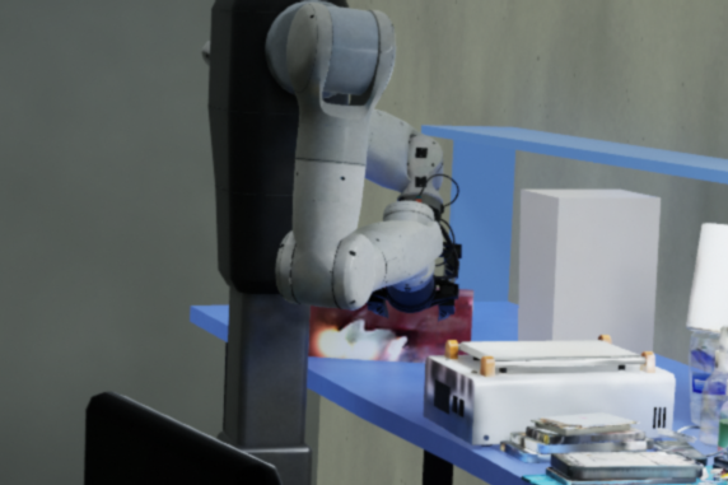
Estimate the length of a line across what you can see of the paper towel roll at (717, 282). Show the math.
True span ≈ 14.8 cm
Endpoints: (711, 332), (726, 225)
Span in the image = √((726 − 711)² + (332 − 225)²) = 108 px
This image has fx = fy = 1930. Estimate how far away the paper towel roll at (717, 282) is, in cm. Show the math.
Depth = focal length × true span ÷ span in the image = 1930 × 14.8 ÷ 108 = 264.5 cm
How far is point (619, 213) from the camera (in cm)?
294.8
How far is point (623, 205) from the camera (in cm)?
294.9
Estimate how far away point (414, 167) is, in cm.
330.0
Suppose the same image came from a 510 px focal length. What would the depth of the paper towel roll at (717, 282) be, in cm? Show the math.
Depth = focal length × true span ÷ span in the image = 510 × 14.8 ÷ 108 = 69.9 cm
